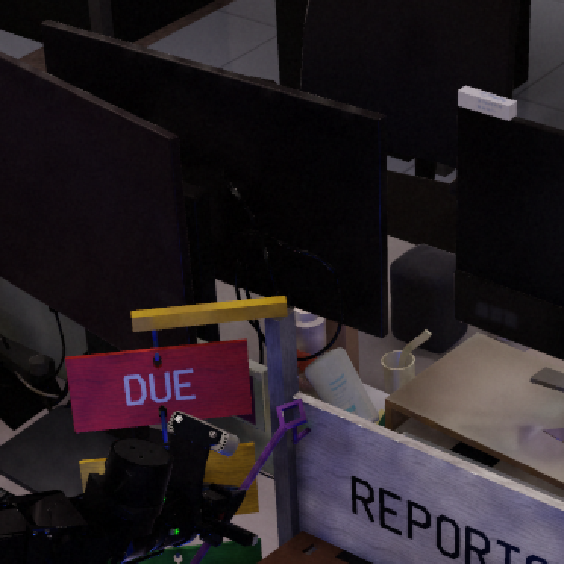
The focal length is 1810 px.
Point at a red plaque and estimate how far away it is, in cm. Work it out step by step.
Location: (128, 378)
Edge pixels: (70, 395), (249, 376)
Size in pixels = √((249 − 70)² + (395 − 376)²) = 180 px
True size ≈ 19.2 cm
Distance from the camera = focal length × true size / size in pixels = 1810 × 19.2 / 180 = 193.1 cm
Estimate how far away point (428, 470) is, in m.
1.885
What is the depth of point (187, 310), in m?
1.888
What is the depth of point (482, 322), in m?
2.271
